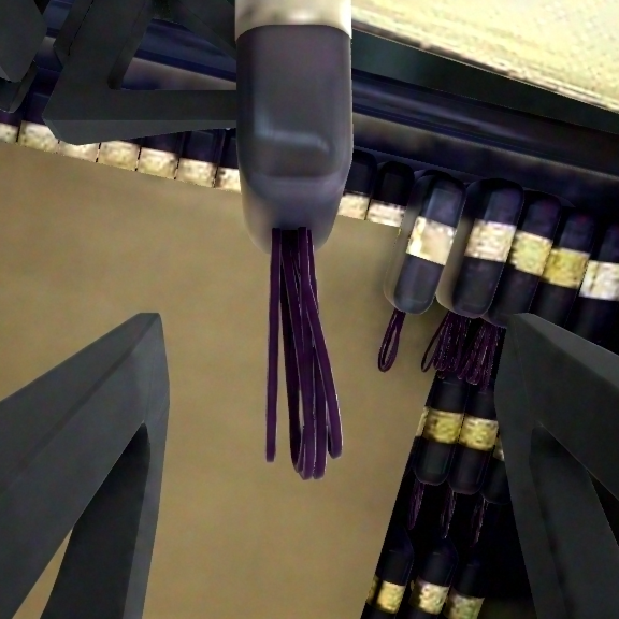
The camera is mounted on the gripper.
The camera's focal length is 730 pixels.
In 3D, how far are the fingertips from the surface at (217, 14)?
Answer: Approx. 158 millimeters
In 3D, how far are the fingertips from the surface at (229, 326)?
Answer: Approx. 410 millimeters
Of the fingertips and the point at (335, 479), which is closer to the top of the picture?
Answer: The fingertips
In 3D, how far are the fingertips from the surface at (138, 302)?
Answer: Approx. 418 millimeters
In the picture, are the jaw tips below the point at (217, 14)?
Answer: Yes
